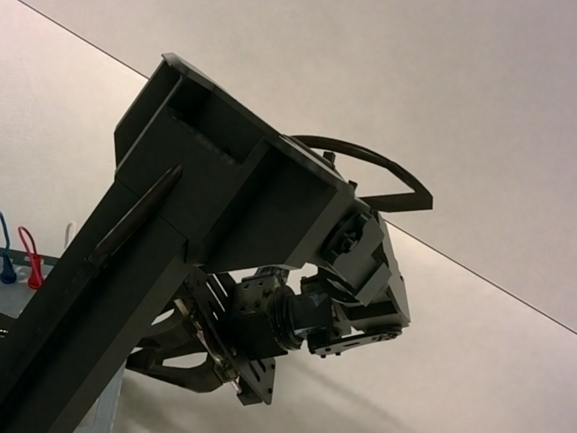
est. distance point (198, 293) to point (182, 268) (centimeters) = 31.9
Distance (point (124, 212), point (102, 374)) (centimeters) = 6.4
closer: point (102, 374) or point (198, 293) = point (102, 374)
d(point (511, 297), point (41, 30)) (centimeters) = 64.1
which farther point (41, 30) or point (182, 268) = point (41, 30)
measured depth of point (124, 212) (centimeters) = 37.1
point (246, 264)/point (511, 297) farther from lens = point (511, 297)
